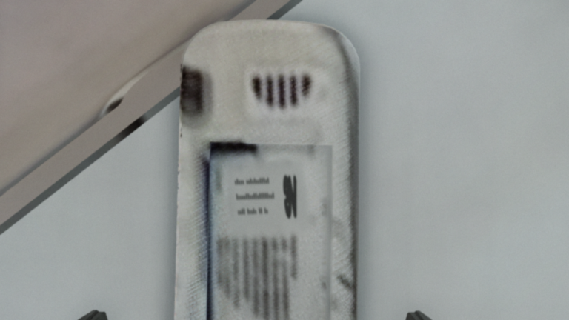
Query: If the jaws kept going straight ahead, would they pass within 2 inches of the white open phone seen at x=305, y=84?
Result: yes
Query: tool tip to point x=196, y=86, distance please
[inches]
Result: 2.5
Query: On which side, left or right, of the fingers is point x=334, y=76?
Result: right
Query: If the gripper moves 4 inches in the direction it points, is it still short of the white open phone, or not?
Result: no
